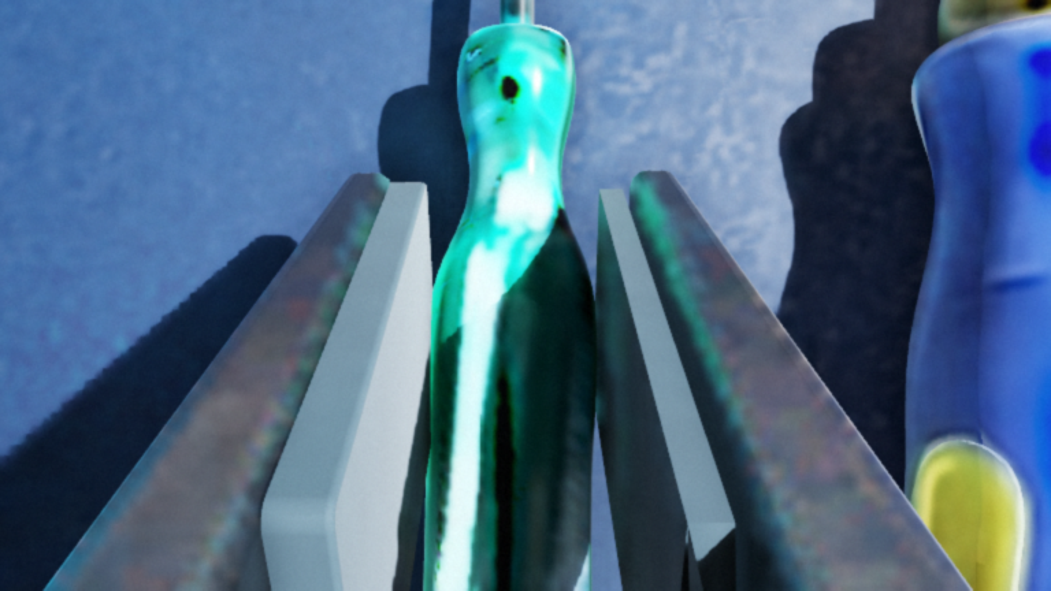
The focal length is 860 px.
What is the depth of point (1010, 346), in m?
0.07
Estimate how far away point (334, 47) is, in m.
0.09
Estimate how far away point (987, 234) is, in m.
0.07
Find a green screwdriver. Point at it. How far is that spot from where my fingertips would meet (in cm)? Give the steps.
Where the fingertips would meet: at (512, 291), depth ≈ 7.8 cm
Green screwdriver: at (501, 277), depth ≈ 7.2 cm
Ahead = object depth - fingertip depth = 7.2 - 7.8 = -0.6 cm
Right of the fingertips ≈ -0.1 cm
Down from the fingertips ≈ -0.1 cm
Total distance = √(ahead² + right² + down²) = √((-0.6)² + (-0.1)² + (-0.1)²) = 0.6 cm
